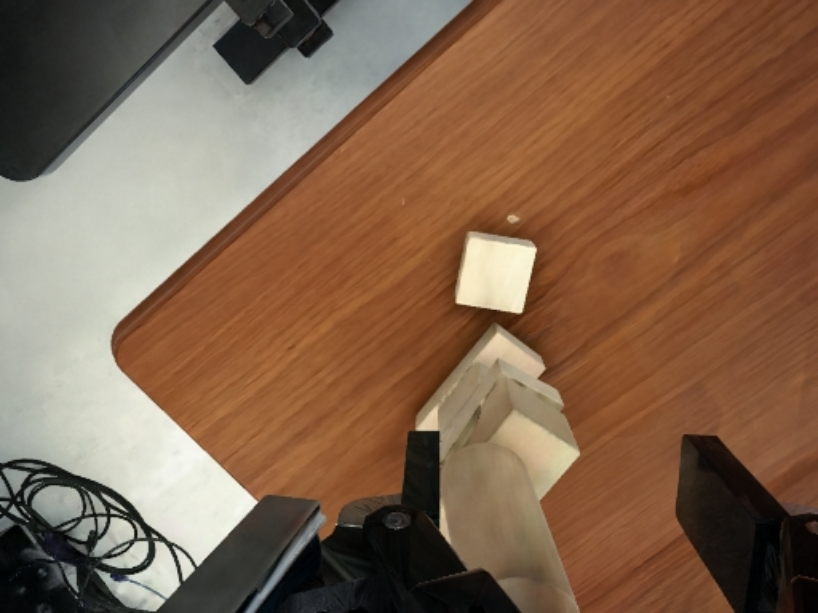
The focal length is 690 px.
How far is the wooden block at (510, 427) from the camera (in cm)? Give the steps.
Real size ≈ 4.0 cm
Endpoints: (480, 405), (567, 469)
Size in the image = √((567 − 480)² + (469 − 405)²) = 108 px
Depth = focal length × real size ÷ size in the image = 690 × 4.0 ÷ 108 = 25.6 cm
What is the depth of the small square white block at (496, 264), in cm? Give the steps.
Real size ≈ 3.1 cm
Endpoints: (489, 308), (501, 236)
Size in the image = √((501 − 489)² + (308 − 236)²) = 73 px
Depth = focal length × real size ÷ size in the image = 690 × 3.1 ÷ 73 = 29.3 cm
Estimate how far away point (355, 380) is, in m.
0.329
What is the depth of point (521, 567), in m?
0.189
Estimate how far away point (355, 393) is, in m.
0.331
